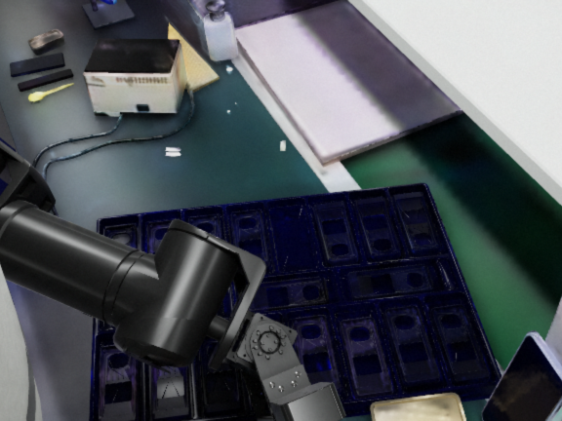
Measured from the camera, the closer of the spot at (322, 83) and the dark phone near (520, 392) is the dark phone near (520, 392).
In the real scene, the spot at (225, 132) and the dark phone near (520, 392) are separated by 619 mm, point to point.
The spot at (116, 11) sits 1430 mm from the camera.
